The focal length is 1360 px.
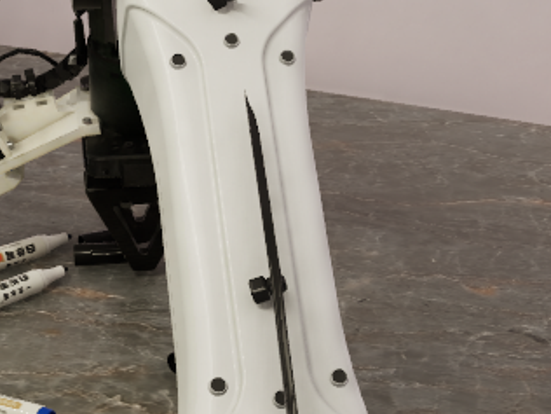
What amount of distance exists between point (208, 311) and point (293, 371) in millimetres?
30

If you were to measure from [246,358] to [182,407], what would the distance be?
2.7cm

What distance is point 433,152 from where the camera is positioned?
3.417 ft

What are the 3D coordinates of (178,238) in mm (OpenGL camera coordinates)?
(-29, -9, -405)

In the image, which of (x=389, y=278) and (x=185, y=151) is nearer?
(x=185, y=151)

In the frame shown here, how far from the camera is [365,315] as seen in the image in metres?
0.800

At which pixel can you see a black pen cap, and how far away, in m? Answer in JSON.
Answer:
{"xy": [82, 250], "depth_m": 0.847}

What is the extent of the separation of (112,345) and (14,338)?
0.056 m

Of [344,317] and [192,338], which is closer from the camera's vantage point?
[192,338]

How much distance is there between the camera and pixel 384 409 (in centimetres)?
70.6

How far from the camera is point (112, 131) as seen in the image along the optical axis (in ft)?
2.563

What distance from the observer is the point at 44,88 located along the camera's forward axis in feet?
2.573

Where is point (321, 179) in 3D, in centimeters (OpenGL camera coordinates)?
(3.4, 2.0, -99.0)

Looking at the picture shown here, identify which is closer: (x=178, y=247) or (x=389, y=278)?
(x=178, y=247)

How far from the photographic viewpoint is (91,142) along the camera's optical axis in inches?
30.34

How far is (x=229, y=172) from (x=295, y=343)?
0.058m

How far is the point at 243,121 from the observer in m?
0.419

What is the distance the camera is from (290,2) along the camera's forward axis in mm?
442
